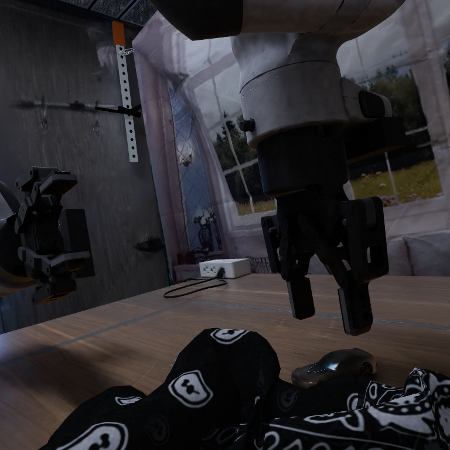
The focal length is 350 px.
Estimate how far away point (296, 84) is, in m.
0.27
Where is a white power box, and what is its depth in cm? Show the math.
Position in the image: (242, 268)
Edges: (199, 270), (251, 268)
Apparent size = √((251 − 199)² + (270 − 268)²) = 52 px
Actual size ≈ 15.5 cm
Depth = focal length × actual size / apparent size = 350 × 15.5 / 52 = 104.3 cm
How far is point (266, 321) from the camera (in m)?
0.53
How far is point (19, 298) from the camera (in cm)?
178.6
